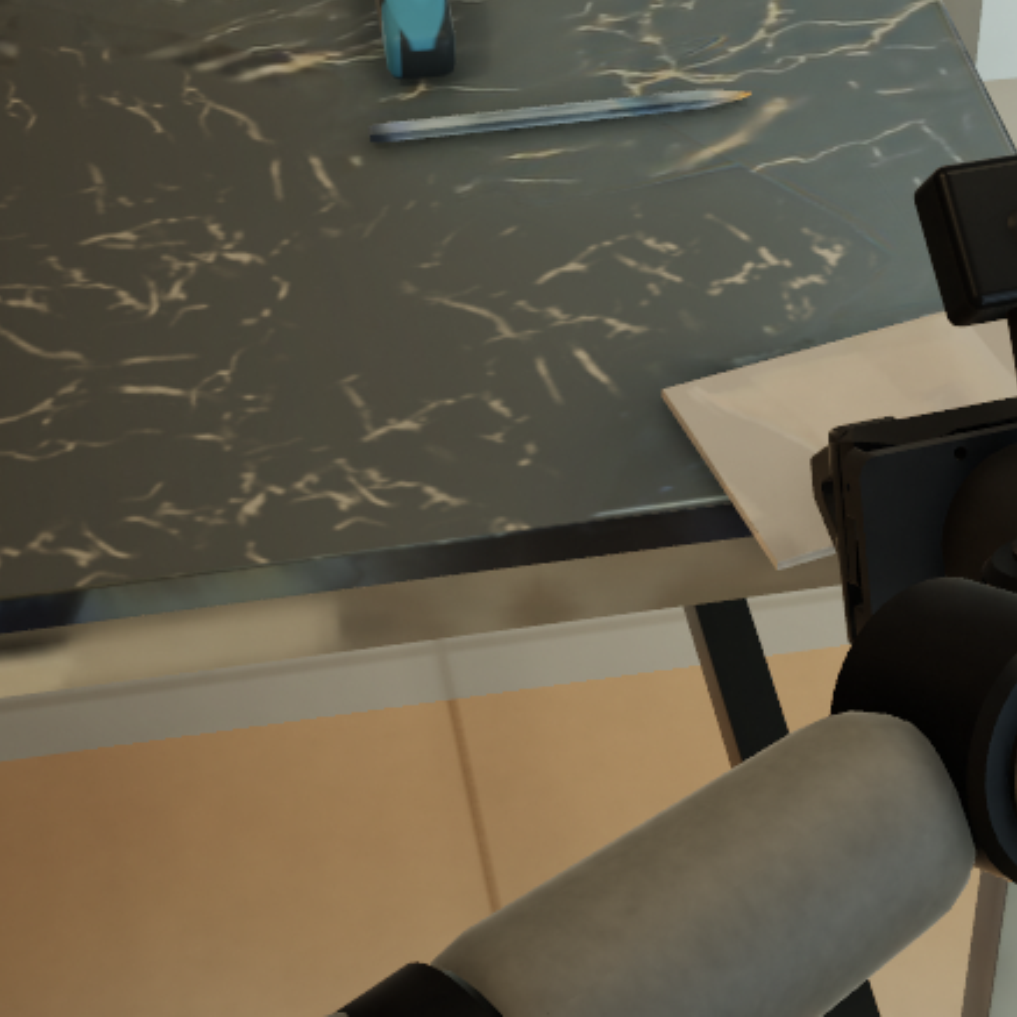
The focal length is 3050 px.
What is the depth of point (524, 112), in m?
1.13
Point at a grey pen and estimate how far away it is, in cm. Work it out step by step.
Location: (489, 124)
Edge pixels: (367, 134), (751, 94)
Size in the image = √((751 − 367)² + (134 − 94)²) = 386 px
Actual size ≈ 14.5 cm
Depth = focal length × actual size ÷ size in the image = 3050 × 14.5 ÷ 386 = 114.6 cm
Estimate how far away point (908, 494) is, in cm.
85.0
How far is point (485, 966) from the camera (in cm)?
63.2
